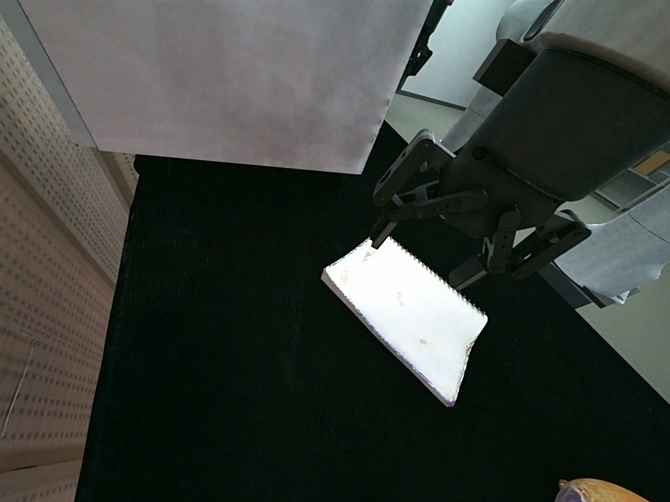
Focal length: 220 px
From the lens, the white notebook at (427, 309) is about 31.7 centimeters away.
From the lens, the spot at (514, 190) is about 14.5 centimeters away.
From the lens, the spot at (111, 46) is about 20.9 centimeters away.
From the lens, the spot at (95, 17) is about 19.4 centimeters away.
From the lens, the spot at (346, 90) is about 29.6 centimeters away.
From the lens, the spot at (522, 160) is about 11.6 centimeters away.
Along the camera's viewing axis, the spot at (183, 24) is 21.1 centimeters out.
